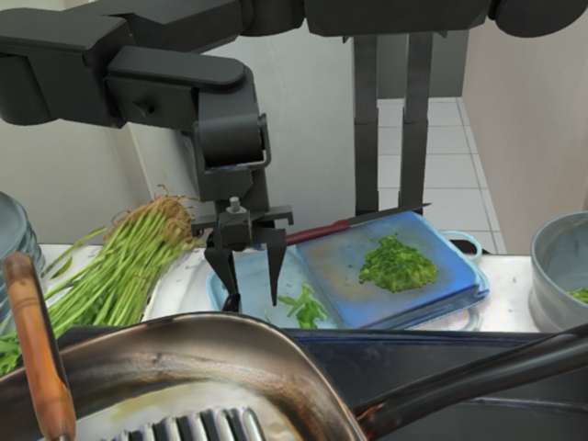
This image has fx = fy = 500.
Roughly how far is the knife near x=364, y=219 from the cutting board near x=369, y=310 in the actual scene? (in millimeters) Digits only.
=> 161
Find which of the knife near x=364, y=219 and the wooden handled utensil near x=49, y=390 lies farther from the camera.
=> knife
How big is the depth gap between the loose green stem near x=96, y=231 and the green leaf sprig near x=306, y=297? (in millimeters) Digits only.
=> 153
I want to know how far the spot at x=336, y=276 is from the camera. (in millimeters) Digits only.
=> 581
Find the depth of the cutting board near x=369, y=310. (in millimeters) Digits only.
=> 532
Tell me how far into the scene the spot at x=364, y=130 sits, measured from the camera. (in millimeters) Digits only.
=> 965
